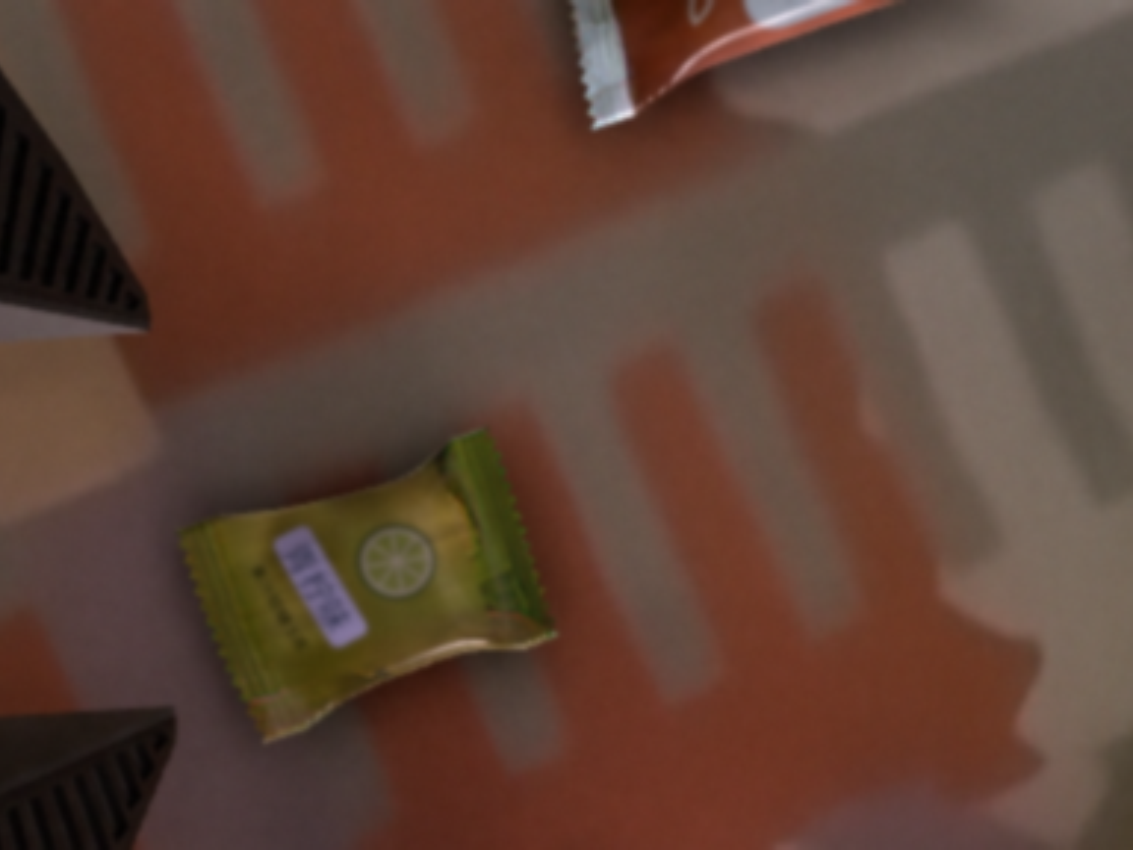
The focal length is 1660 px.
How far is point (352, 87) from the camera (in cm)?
24.3
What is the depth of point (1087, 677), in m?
0.25
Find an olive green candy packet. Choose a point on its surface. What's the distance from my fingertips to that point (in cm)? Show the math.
Where the fingertips would meet: pixel (59, 524), depth ≈ 20.1 cm
Olive green candy packet: pixel (449, 562), depth ≈ 23.1 cm
Ahead = object depth - fingertip depth = 23.1 - 20.1 = 3.0 cm
Right of the fingertips ≈ 4.2 cm
Down from the fingertips ≈ 0.7 cm
Total distance = sqrt(ahead^2 + right^2 + down^2) = sqrt(3.0^2 + 4.2^2 + 0.7^2) = 5.2 cm
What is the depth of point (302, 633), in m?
0.23
